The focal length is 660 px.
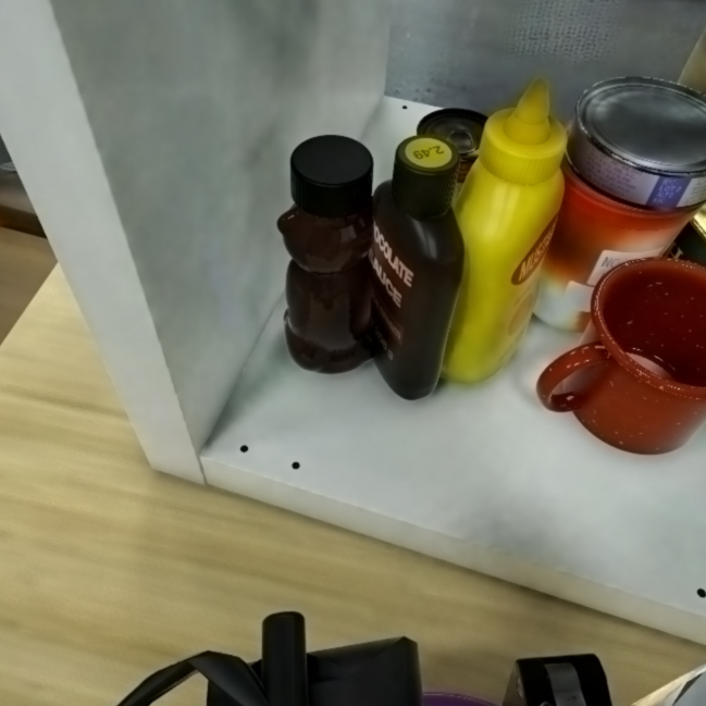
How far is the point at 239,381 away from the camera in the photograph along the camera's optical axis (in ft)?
1.342

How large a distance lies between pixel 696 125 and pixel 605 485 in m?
0.203

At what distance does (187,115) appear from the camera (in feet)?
0.842

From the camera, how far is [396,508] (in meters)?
0.364

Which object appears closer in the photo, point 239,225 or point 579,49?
point 239,225

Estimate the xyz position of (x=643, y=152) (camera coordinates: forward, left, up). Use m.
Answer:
(0.334, -0.148, 0.102)

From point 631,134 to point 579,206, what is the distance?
4.4cm

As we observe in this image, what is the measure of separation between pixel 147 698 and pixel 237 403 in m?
0.272

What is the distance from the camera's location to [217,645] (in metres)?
0.356

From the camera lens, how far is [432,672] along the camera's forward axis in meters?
0.352

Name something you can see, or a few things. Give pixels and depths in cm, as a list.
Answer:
- dark brown bottle (401, 249): 31.6 cm
- honey bottle (332, 170): 30.5 cm
- red mug (647, 380): 32.7 cm

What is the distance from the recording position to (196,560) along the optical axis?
15.05 inches

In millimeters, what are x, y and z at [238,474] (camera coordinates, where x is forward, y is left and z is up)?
(381, 66, -70)

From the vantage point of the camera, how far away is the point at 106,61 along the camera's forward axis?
0.199 meters

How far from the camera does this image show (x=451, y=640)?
1.189 ft

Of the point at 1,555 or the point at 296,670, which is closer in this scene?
the point at 296,670

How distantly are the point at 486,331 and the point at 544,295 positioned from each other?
7.8cm

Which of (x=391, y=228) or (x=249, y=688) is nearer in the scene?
(x=249, y=688)
